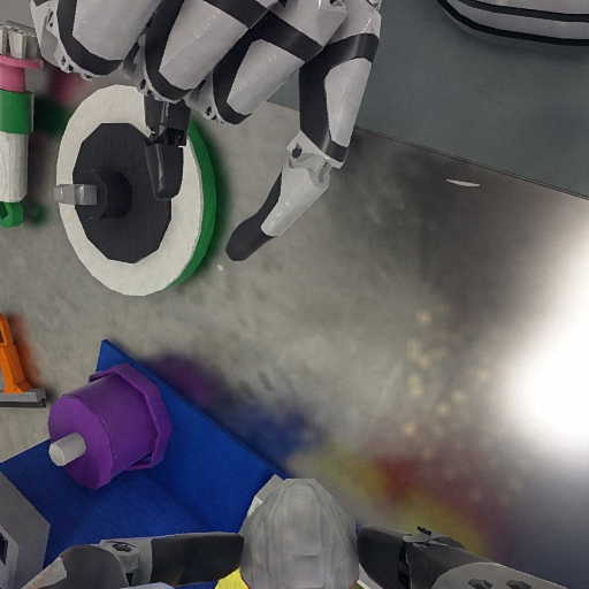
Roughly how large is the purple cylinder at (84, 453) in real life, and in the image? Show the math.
Physical size ≈ 7.0 cm
Edge pixels: (56, 400), (102, 486)
Size in pixels = √((102 − 56)² + (486 − 400)²) = 98 px
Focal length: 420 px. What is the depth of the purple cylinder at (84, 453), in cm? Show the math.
Depth = focal length × physical size ÷ size in pixels = 420 × 7.0 ÷ 98 = 30.0 cm
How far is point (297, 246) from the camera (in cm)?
25.2
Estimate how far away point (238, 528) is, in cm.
31.5
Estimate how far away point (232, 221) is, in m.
0.271
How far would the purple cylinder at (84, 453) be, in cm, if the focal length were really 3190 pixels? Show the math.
Depth = focal length × physical size ÷ size in pixels = 3190 × 7.0 ÷ 98 = 227.9 cm
